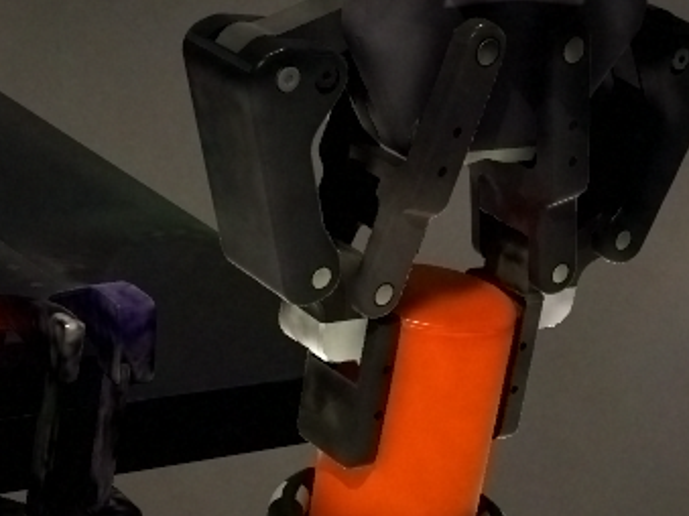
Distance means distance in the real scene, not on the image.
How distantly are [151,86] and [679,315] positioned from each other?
57.5 centimetres

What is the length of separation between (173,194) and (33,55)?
0.652 ft

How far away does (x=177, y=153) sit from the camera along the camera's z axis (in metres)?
2.136

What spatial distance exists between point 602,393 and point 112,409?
1.215 meters

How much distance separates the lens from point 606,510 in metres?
2.145

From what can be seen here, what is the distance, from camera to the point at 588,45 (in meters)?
0.458

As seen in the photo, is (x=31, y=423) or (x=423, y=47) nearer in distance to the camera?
(x=423, y=47)

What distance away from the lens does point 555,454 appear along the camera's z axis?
7.017 feet

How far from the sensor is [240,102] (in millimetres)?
418

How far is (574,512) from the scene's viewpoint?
215.3 centimetres

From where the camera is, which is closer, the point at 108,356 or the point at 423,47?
the point at 423,47

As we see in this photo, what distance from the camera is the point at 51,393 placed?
940 mm

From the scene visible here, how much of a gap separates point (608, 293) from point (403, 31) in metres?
1.664

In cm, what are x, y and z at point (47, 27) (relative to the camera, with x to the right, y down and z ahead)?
(-29.9, -23.2, 212.8)

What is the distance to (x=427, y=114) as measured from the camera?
1.453 feet

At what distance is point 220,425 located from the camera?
101.5 centimetres

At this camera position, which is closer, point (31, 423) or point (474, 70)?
point (474, 70)

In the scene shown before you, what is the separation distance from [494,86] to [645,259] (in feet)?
5.331

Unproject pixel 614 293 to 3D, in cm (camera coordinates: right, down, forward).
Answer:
(26.7, 3.5, 207.5)

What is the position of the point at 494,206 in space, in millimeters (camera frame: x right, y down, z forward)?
(35, -12, 489)

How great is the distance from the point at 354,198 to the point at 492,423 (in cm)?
6.3
